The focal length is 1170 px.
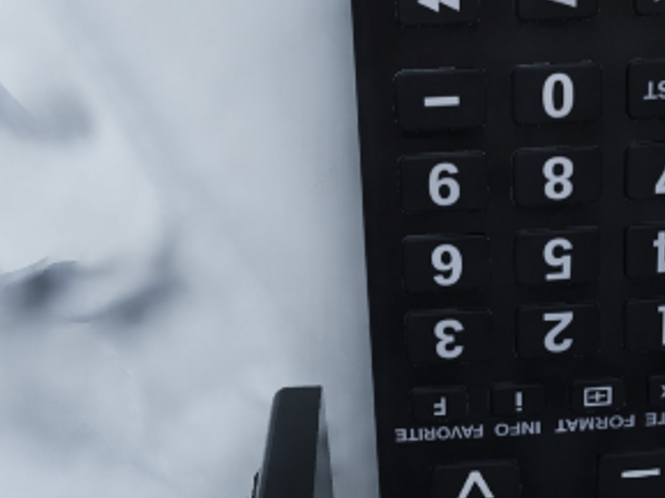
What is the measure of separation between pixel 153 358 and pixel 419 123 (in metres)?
0.06

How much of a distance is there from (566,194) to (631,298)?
0.057 ft

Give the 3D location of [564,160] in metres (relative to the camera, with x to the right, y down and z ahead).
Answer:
(0.029, -0.011, 0.146)

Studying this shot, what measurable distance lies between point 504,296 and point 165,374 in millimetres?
52

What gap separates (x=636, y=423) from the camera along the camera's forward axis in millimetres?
159

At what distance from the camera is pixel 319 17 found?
0.532 ft

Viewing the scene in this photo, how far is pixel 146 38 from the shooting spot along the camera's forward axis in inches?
6.38

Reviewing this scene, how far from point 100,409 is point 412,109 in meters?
0.07

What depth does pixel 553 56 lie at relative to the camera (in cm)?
14.3

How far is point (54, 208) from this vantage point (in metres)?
0.16

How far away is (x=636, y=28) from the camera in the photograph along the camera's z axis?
0.465 ft

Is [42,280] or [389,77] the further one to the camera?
[42,280]

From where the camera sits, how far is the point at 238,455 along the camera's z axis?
17.3cm

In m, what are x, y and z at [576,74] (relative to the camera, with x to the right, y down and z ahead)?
(0.030, -0.021, 0.142)

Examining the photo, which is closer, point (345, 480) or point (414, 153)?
point (414, 153)

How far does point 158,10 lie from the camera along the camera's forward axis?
0.16 m

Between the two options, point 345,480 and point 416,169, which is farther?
point 345,480

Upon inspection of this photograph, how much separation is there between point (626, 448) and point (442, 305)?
3.4 centimetres

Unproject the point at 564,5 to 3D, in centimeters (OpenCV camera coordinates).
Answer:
(2.8, -2.9, 14.0)

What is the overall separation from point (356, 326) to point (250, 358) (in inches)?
0.65

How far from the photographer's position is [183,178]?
16.7 centimetres
